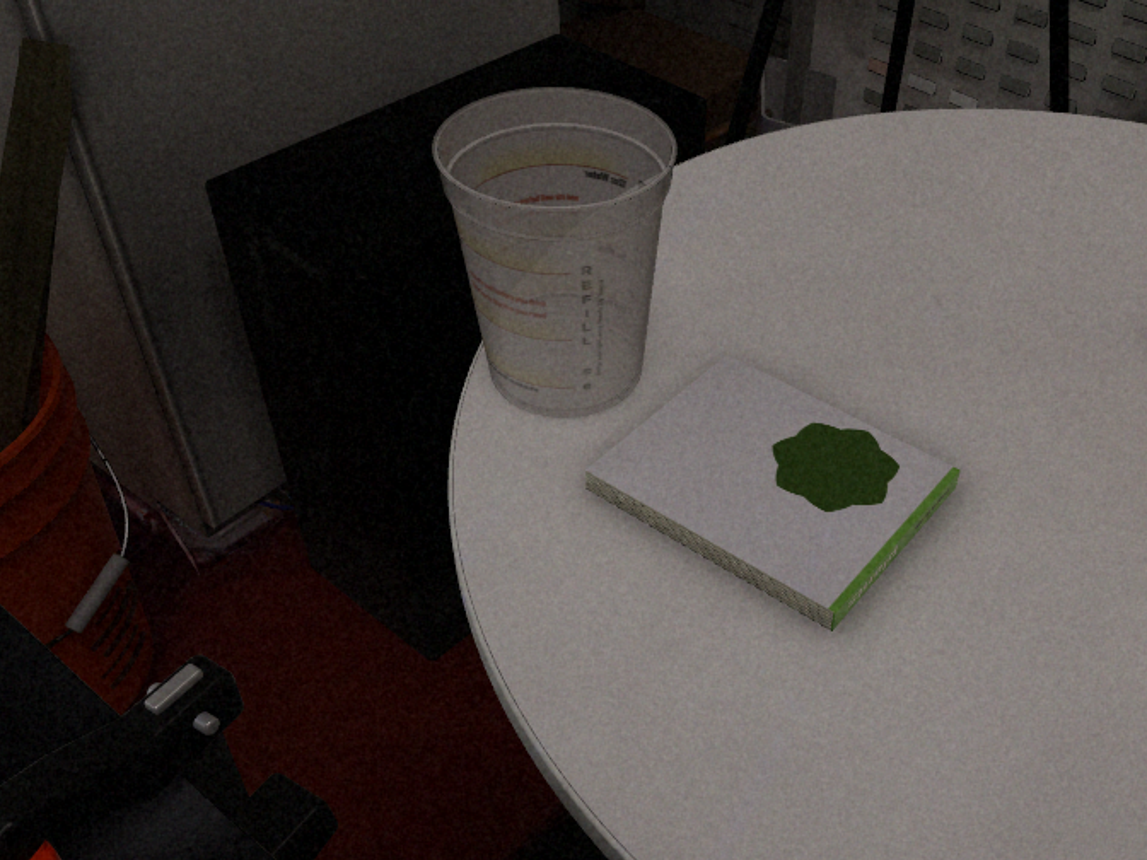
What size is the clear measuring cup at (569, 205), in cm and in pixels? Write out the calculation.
Real size ≈ 13.4 cm
Edges: (538, 87), (621, 402)
Size in pixels = √((621 - 538)² + (402 - 87)²) = 326 px
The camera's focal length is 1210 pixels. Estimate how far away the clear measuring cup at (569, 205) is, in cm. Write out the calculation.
Depth = focal length × real size / size in pixels = 1210 × 13.4 / 326 = 49.7 cm
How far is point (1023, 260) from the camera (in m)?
0.629
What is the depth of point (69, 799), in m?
0.279
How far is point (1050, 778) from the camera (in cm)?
40.6
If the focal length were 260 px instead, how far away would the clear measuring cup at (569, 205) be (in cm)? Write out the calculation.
Depth = focal length × real size / size in pixels = 260 × 13.4 / 326 = 10.7 cm
